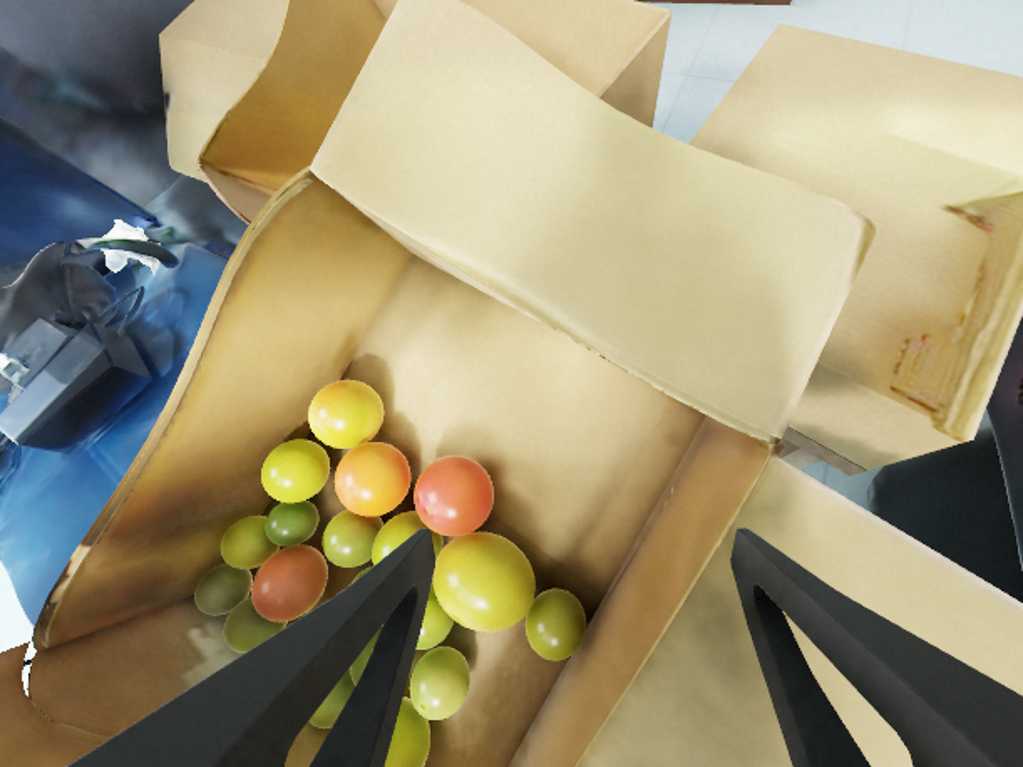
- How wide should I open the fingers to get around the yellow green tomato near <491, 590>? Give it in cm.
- I'd say 6.1 cm.
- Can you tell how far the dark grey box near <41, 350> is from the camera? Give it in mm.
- Its depth is about 506 mm.
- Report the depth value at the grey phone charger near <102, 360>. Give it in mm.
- I'd estimate 491 mm.
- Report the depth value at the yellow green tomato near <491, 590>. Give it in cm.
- About 23.6 cm from the camera.
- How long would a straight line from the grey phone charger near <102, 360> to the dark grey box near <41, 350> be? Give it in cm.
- Just about 9.5 cm.
